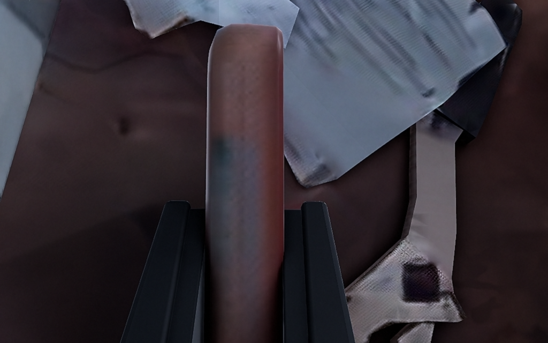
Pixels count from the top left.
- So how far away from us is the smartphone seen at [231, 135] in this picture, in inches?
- That's 3.3 in.
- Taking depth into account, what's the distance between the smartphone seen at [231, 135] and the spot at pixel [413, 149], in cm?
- roughly 19.8 cm
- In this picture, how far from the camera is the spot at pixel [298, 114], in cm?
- Its depth is about 26.9 cm.
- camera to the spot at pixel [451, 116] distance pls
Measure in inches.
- 10.6 in.
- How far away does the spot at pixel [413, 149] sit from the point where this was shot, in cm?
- Around 26.9 cm.
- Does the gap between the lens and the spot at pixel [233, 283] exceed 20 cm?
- no
